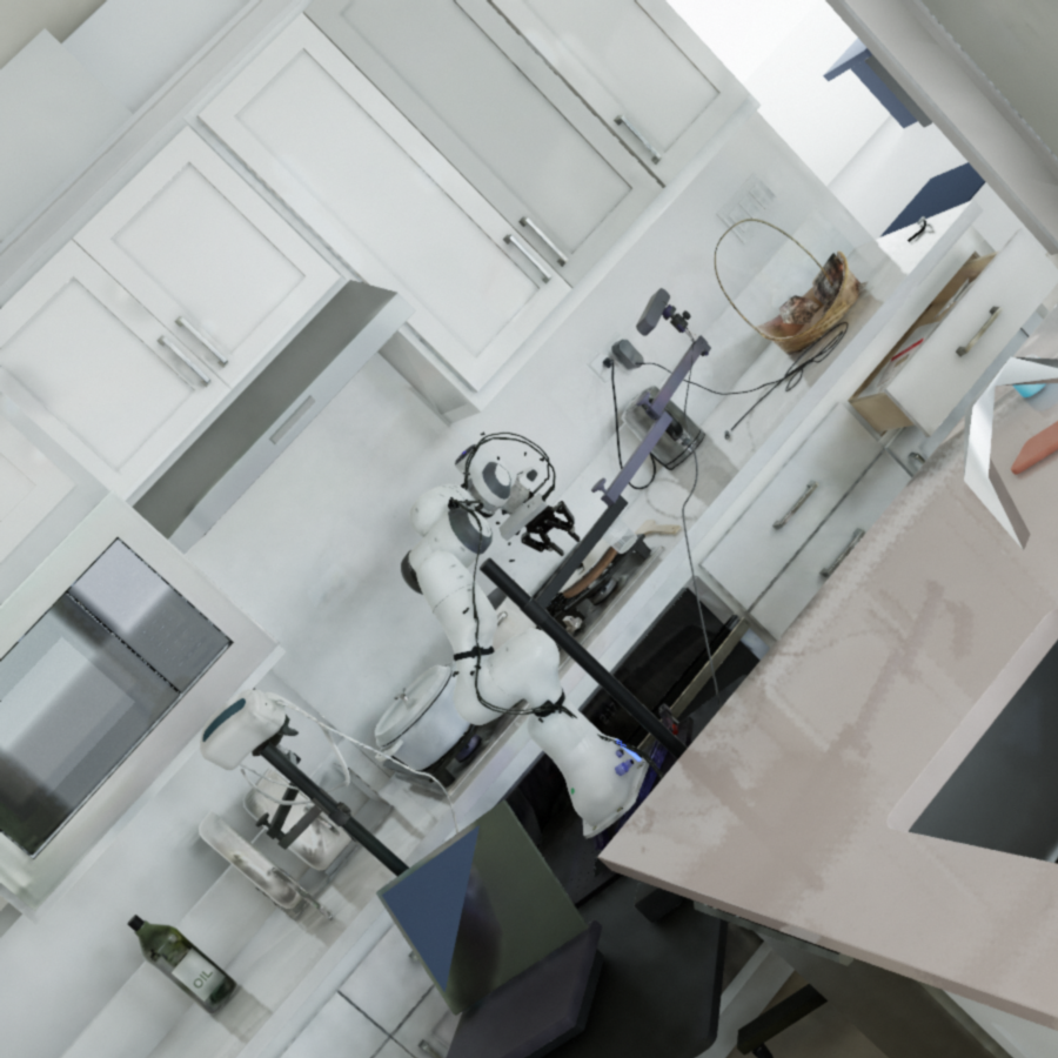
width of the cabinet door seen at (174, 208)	0.48 metres
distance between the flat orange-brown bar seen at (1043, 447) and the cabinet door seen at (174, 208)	2.19 metres
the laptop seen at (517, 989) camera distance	3.47 metres
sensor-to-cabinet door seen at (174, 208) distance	4.30 metres
